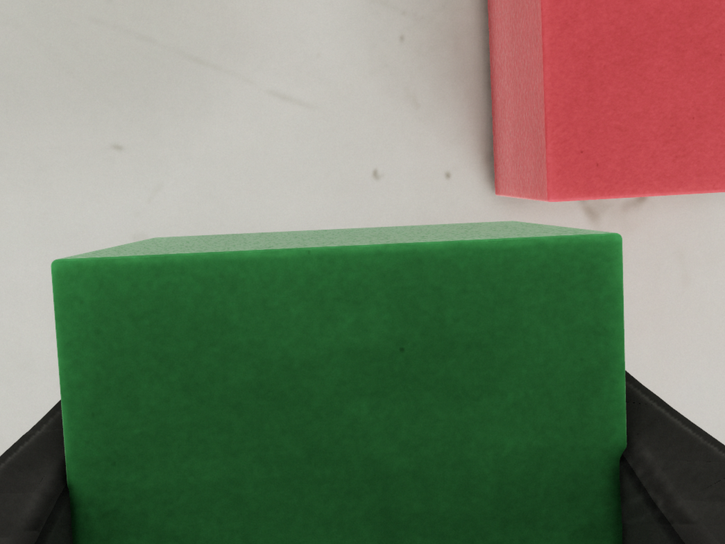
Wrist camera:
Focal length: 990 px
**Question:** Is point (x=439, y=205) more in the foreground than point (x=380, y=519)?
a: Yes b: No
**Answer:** b

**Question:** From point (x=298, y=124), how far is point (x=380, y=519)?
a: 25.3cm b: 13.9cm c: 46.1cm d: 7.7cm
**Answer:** b

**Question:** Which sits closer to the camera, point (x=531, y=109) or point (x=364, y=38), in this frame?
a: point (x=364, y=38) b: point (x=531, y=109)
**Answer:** b

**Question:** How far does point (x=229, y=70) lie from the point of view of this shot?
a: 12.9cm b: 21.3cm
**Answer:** b

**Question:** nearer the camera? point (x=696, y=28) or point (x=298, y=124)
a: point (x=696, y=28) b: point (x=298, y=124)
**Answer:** a

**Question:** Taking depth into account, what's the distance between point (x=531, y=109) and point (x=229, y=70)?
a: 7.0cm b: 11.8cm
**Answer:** a

